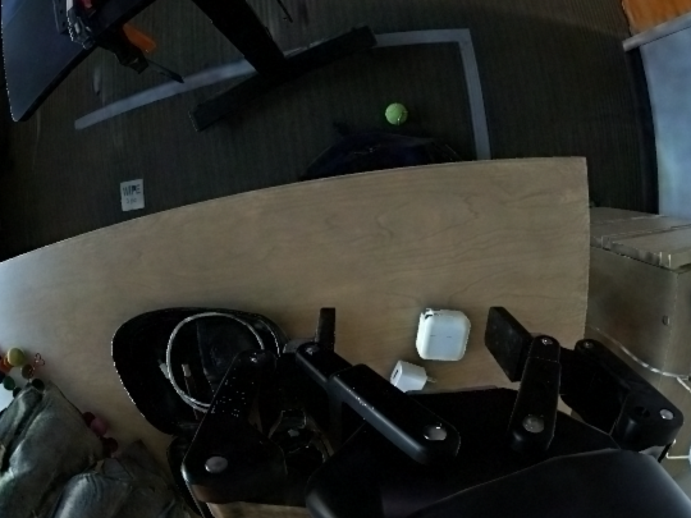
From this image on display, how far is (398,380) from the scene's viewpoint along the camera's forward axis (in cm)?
31.5

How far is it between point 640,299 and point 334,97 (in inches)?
37.38

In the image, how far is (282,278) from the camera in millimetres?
326

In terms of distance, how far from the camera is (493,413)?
8.1 cm

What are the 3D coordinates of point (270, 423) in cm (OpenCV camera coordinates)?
(-2.6, 5.6, 10.7)

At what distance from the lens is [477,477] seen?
2.41 inches

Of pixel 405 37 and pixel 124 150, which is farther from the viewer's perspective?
pixel 124 150

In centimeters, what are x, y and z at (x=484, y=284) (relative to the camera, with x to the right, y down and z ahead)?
(13.6, 2.4, 31.9)

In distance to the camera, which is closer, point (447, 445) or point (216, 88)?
point (447, 445)

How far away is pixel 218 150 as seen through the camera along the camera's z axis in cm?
102.5

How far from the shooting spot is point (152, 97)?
990mm

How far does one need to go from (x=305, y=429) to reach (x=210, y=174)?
0.919 meters

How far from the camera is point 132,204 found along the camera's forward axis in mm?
1064

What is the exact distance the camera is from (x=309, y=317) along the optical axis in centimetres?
33.3

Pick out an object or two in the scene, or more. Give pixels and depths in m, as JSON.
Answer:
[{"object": "colorful bead garland", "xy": [12, 360], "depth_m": 0.346}, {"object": "grey cloth", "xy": [41, 458], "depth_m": 0.253}, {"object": "white charging cable", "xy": [210, 313], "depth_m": 0.298}]

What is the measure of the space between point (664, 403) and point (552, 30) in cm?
134.1

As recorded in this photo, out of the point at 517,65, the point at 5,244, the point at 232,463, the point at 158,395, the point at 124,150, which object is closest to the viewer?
the point at 232,463

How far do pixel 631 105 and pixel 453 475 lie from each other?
59.42 inches
